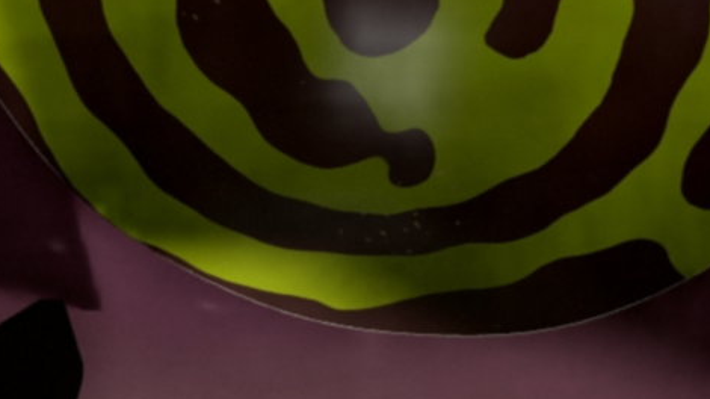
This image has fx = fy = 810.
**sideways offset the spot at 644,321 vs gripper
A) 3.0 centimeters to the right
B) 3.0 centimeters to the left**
A) 3.0 centimeters to the right

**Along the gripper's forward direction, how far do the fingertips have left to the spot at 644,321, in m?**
0.008 meters

